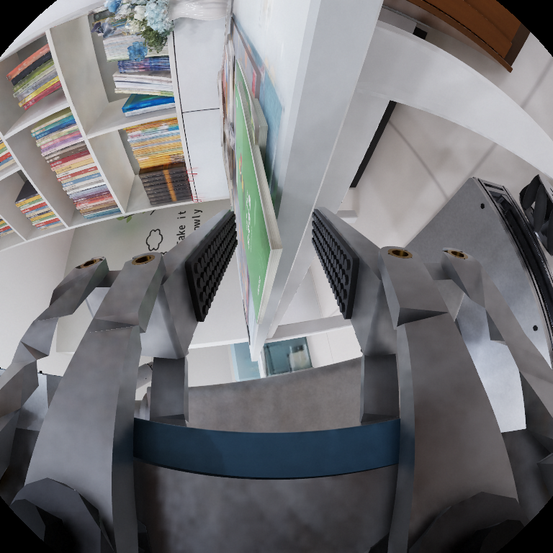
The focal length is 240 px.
Query: how far till the fingertips are even with the green book at [261, 130]
Result: 4.1cm
Query: fingers -> the surface at [487, 255]: lateral, vertical, depth?
Result: 37.9cm right, 7.4cm down, 17.1cm forward
Query: Determine the lateral and vertical displacement of the end effector required to align it with the green book at [261, 130] in the end effector's frame.
Result: 0.9cm left, 5.8cm up
Query: Checking: how far is the surface at [300, 397] from my camera right now?
Result: 33.7cm
Query: How far should the hand move laterally to line up with the surface at [300, 397]?
Result: 3.8cm right
Query: Give the horizontal offset in the image from the fingertips to the surface at [239, 395].
Result: 5.4cm left
